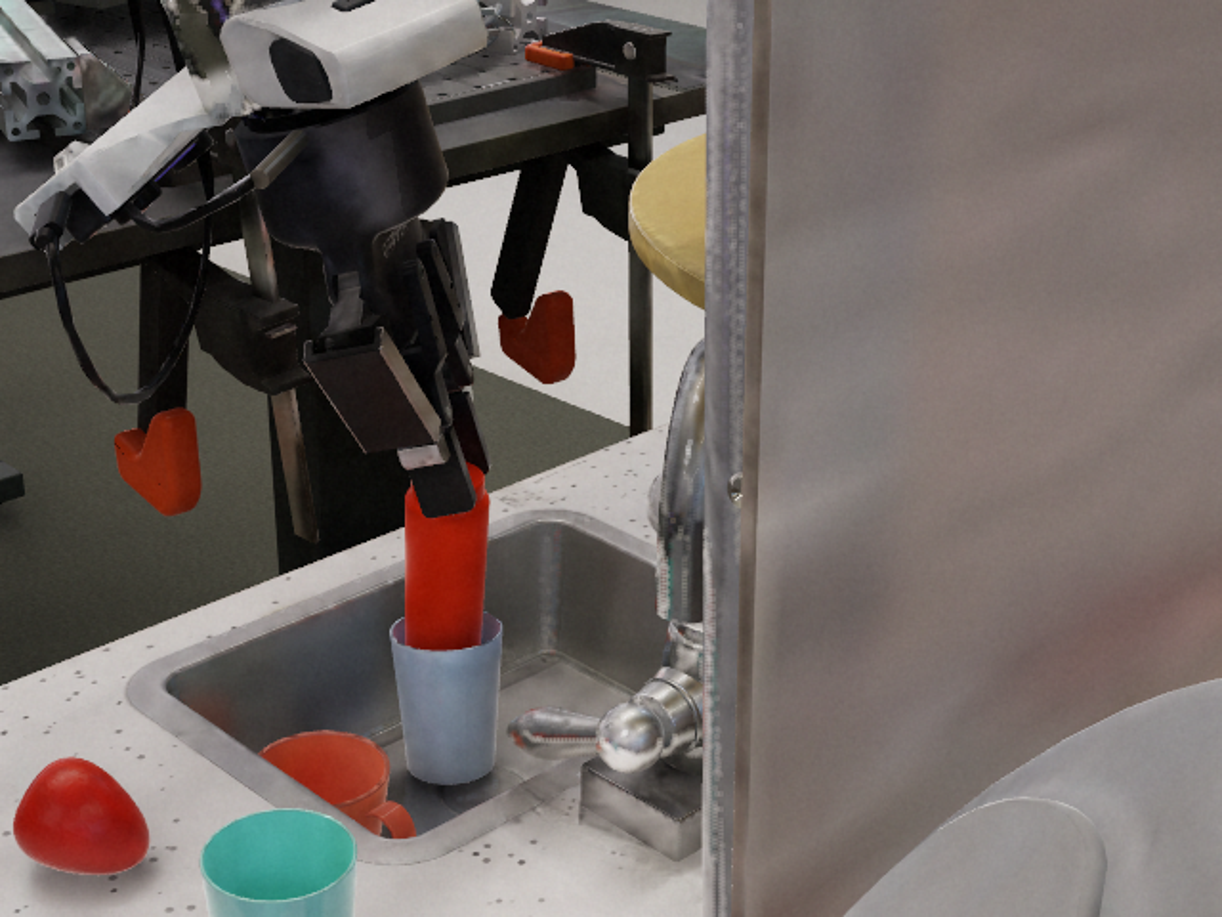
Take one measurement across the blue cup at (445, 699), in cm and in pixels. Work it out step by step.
Actual size ≈ 4.2 cm
Edge pixels: (399, 703), (497, 696)
Size in the image = √((497 − 399)² + (703 − 696)²) = 98 px
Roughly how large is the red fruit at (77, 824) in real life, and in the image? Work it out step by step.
Actual size ≈ 4.4 cm
Edge pixels: (32, 779), (123, 870)
Size in the image = √((123 − 32)² + (870 − 779)²) = 129 px
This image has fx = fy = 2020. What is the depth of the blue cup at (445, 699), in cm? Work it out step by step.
Depth = focal length × actual size ÷ size in the image = 2020 × 4.2 ÷ 98 = 86.6 cm
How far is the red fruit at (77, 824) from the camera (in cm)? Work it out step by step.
Depth = focal length × actual size ÷ size in the image = 2020 × 4.4 ÷ 129 = 68.9 cm
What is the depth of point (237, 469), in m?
2.320
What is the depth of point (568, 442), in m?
2.401
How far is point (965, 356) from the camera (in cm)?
53.4
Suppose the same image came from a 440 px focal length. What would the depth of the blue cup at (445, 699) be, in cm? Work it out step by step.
Depth = focal length × actual size ÷ size in the image = 440 × 4.2 ÷ 98 = 18.9 cm
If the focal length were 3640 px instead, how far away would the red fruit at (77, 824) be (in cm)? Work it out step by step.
Depth = focal length × actual size ÷ size in the image = 3640 × 4.4 ÷ 129 = 124.2 cm
